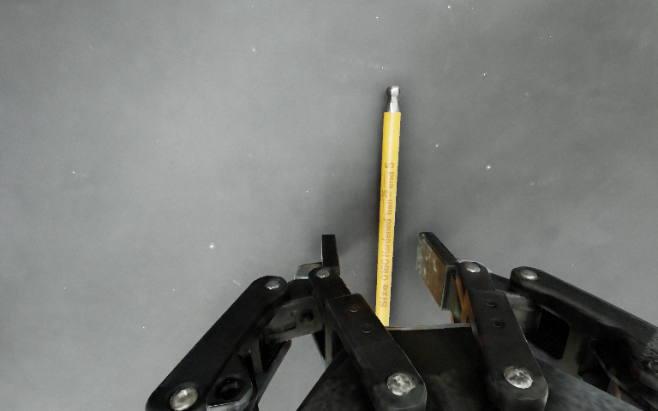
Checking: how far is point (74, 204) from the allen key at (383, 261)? 6 inches
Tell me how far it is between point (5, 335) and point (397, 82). 10 inches
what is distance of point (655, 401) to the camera 3 inches
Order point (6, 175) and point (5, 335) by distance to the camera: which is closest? Point (6, 175)
